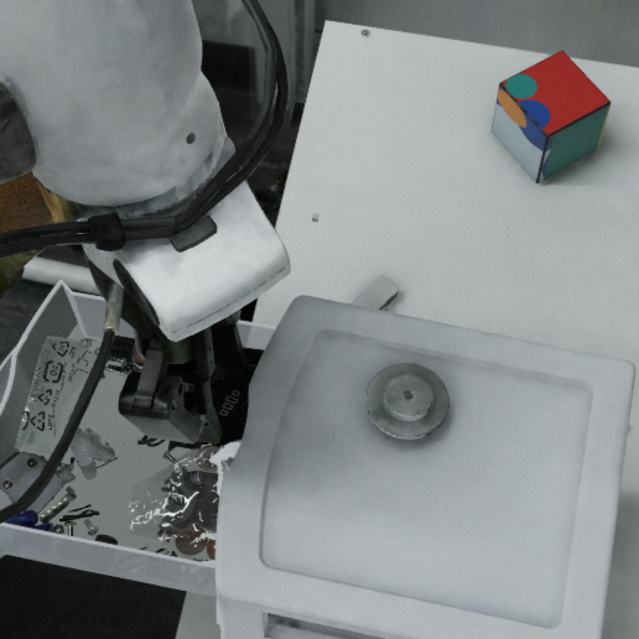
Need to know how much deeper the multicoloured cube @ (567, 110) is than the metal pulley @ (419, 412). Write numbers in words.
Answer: twenty-seven centimetres
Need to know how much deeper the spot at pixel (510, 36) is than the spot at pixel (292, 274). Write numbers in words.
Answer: one hundred seven centimetres
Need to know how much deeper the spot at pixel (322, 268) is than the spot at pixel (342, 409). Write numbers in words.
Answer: twenty-five centimetres
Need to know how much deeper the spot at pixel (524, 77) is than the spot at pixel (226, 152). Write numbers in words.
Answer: forty centimetres
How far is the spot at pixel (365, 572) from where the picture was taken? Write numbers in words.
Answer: seventy-six centimetres
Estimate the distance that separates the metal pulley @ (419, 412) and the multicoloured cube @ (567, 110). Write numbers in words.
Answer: thirty-five centimetres
